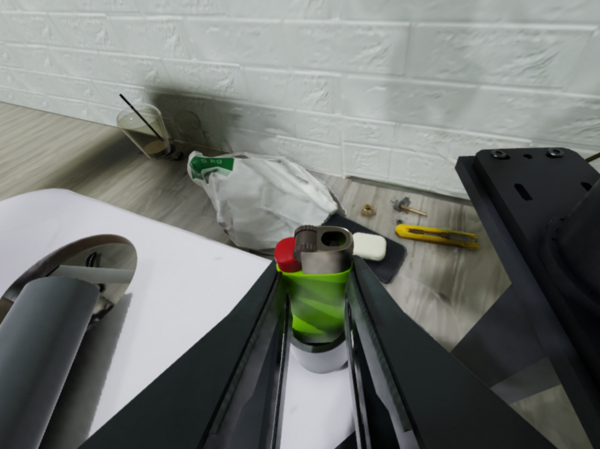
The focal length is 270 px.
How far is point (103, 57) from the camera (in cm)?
63.6
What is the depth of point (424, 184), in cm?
53.7
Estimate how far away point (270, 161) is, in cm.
57.0
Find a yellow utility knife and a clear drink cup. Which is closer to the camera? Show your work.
Yellow utility knife: at (436, 239), depth ≈ 46.1 cm
Clear drink cup: at (139, 129), depth ≈ 62.6 cm
Comparison: 46.1 < 62.6
Answer: yellow utility knife
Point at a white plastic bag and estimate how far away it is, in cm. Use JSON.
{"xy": [253, 218], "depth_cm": 46.1}
